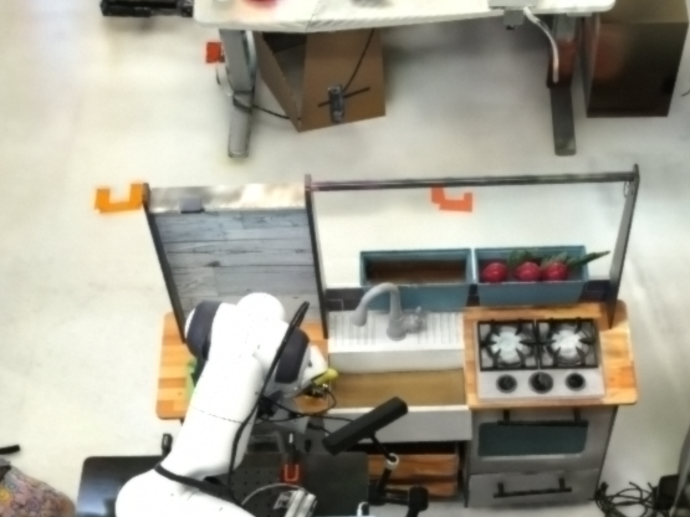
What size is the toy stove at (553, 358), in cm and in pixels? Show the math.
Real span: about 30.1 cm
Edge pixels: (474, 362), (602, 357)
Span in the image = sqrt((602 - 474)^2 + (362 - 357)^2) = 128 px
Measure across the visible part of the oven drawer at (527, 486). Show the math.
Real span: about 33.3 cm
Edge pixels: (470, 490), (596, 482)
Span in the image = sqrt((596 - 470)^2 + (490 - 482)^2) = 126 px
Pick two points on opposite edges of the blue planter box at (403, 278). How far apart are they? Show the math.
Real span: about 26.2 cm
Edge pixels: (359, 280), (473, 277)
Span in the image = sqrt((473 - 359)^2 + (280 - 277)^2) = 114 px
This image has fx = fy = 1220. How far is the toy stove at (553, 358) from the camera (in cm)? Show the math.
Distance = focal length * real span / span in the image = 1220 * 30.1 / 128 = 286.9 cm
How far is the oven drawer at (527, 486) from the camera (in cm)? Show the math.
Distance = focal length * real span / span in the image = 1220 * 33.3 / 126 = 322.4 cm
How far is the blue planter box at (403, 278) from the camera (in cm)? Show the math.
Distance = focal length * real span / span in the image = 1220 * 26.2 / 114 = 280.4 cm
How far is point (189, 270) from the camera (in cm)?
273.2
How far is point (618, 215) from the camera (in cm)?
381.4
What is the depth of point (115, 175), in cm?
390.4
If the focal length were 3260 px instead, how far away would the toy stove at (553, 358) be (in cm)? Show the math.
Distance = focal length * real span / span in the image = 3260 * 30.1 / 128 = 766.6 cm
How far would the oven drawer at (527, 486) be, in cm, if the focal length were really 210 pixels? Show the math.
Distance = focal length * real span / span in the image = 210 * 33.3 / 126 = 55.5 cm
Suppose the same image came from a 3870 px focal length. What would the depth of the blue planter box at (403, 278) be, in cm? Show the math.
Distance = focal length * real span / span in the image = 3870 * 26.2 / 114 = 889.4 cm
